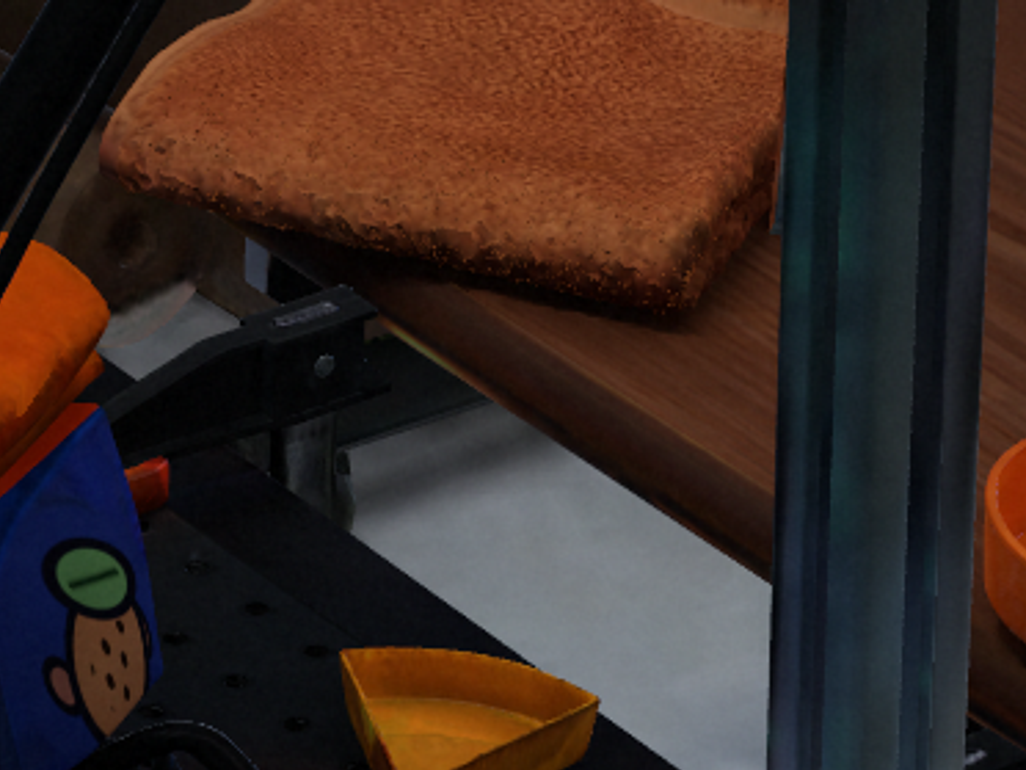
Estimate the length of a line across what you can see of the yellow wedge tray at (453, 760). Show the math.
Real size: about 5.2 cm
Edge pixels: (364, 755), (551, 676)
Size in the image = sqrt((551 - 364)^2 + (755 - 676)^2) = 203 px
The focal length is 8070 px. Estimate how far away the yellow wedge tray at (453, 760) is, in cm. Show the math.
Depth = focal length * real size / size in the image = 8070 * 5.2 / 203 = 206.7 cm
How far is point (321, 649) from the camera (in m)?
2.016
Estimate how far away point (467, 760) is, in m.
1.932
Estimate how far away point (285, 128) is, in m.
2.179
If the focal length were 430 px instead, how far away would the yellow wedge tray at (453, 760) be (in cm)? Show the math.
Depth = focal length * real size / size in the image = 430 * 5.2 / 203 = 11.0 cm
